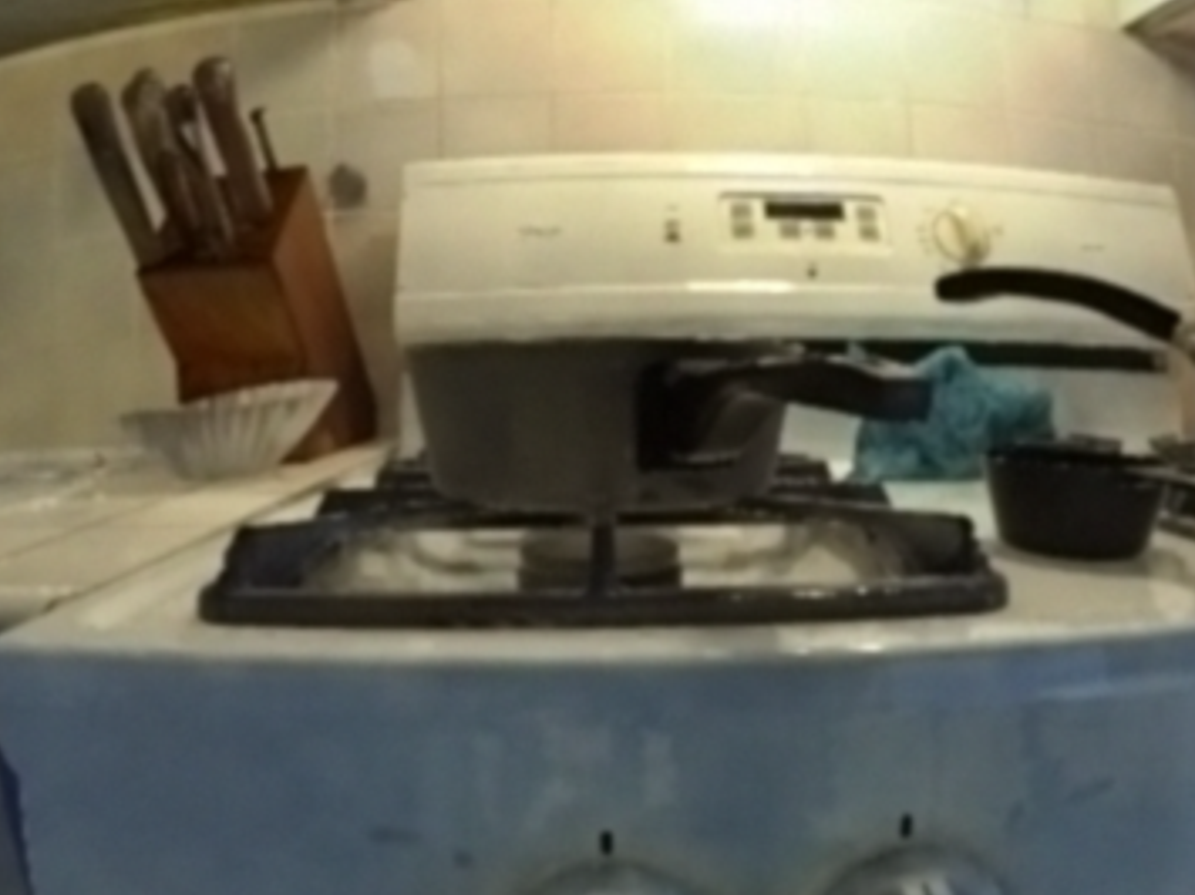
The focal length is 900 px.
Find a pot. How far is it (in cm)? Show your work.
Location: (688, 428)
Edge pixels: (664, 337), (664, 508)
Size in the image = 508 − 337 = 171 px
True size ≈ 5.8 cm
Distance from the camera = focal length × true size ÷ size in the image = 900 × 5.8 ÷ 171 = 30.5 cm
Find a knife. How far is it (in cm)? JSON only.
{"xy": [227, 109], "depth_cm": 50.9}
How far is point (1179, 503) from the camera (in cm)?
36.9
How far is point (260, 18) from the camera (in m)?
0.80
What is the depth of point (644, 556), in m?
0.34
